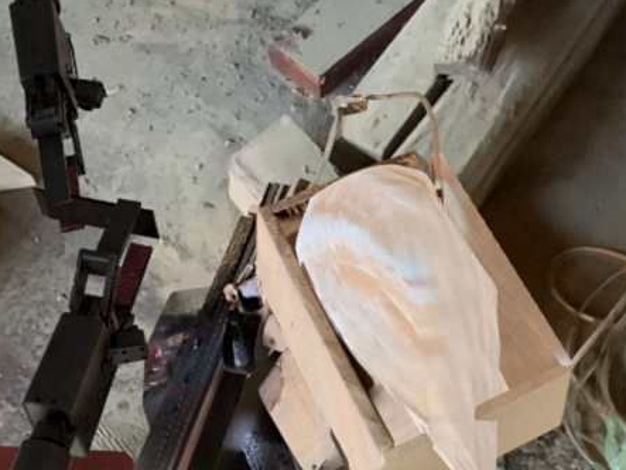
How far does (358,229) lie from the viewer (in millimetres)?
1228

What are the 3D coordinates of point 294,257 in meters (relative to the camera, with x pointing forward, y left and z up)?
(1.282, 0.016, -0.020)

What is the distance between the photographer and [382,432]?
46.54 inches

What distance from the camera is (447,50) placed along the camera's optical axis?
283.1 centimetres

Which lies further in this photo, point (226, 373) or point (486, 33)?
point (486, 33)

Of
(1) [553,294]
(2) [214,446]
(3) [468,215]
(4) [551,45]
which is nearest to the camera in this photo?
(3) [468,215]

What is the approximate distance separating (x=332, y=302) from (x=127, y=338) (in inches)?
8.29

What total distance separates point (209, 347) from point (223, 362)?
7.9 cm

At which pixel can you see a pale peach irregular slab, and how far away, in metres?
[379, 285], 1.216 metres

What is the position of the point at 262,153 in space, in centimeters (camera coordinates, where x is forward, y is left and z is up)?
(281.5, 9.7, 15.7)

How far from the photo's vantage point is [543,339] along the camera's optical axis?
122.7 cm

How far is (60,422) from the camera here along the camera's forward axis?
127.8 cm

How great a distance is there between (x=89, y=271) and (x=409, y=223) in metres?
0.303

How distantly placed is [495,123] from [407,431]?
5.459ft

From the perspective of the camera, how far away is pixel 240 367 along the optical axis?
143.2 cm

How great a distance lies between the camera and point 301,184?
5.239 feet

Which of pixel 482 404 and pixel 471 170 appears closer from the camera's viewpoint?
pixel 482 404

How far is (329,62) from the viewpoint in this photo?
9.995 feet
